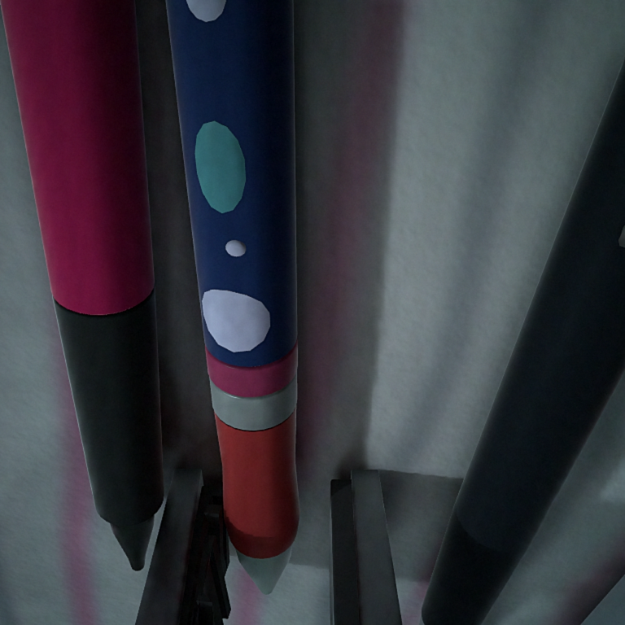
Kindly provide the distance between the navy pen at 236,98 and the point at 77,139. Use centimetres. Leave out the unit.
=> 1.4
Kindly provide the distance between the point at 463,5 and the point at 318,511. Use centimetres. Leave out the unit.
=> 7.6
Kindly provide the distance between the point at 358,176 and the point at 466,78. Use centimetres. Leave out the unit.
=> 1.5
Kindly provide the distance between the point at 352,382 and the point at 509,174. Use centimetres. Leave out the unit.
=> 3.4
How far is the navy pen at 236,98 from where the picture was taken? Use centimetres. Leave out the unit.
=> 6.2
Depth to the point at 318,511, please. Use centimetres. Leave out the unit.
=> 11.5
